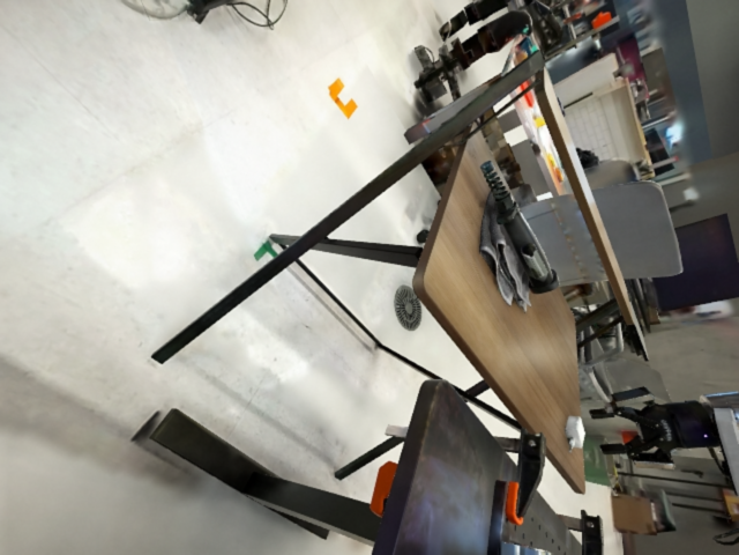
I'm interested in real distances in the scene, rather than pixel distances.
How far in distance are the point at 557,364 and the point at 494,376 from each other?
1.083 ft

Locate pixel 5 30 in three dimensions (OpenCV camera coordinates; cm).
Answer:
(-76.7, -51.9, 71.7)

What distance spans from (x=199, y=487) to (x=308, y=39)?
166.8cm

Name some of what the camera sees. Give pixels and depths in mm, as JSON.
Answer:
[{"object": "white charger", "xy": [573, 431], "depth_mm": 647}]

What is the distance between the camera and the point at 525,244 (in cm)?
56.6

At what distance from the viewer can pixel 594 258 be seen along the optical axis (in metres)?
1.422

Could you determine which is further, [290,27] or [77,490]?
[290,27]

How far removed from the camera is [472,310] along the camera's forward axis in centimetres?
47.2

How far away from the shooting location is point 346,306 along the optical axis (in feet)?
4.248

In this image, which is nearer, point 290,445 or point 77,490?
point 77,490

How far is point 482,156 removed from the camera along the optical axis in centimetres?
65.0

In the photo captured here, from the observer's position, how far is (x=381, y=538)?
27.6cm

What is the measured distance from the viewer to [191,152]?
3.166ft

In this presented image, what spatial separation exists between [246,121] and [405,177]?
934 millimetres

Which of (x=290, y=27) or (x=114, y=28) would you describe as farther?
(x=290, y=27)

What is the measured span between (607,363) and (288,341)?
79.32 inches

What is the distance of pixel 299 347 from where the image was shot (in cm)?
109.5

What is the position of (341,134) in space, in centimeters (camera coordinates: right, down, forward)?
(-12.5, -62.8, 149.9)
